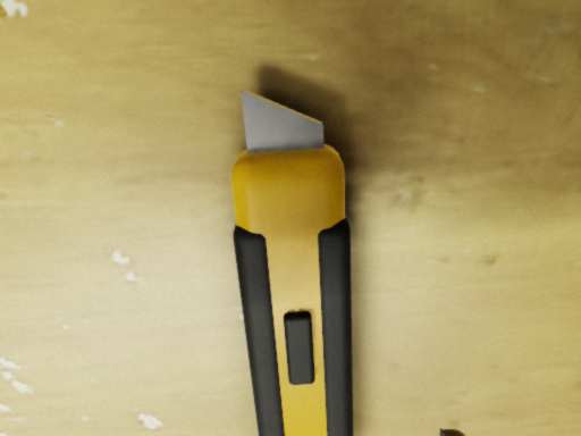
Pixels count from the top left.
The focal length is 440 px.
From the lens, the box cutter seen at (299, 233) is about 0.12 m away.
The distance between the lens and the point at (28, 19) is 0.11 m.
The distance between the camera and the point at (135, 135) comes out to 0.12 m.
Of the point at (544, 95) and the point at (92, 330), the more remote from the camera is the point at (92, 330).
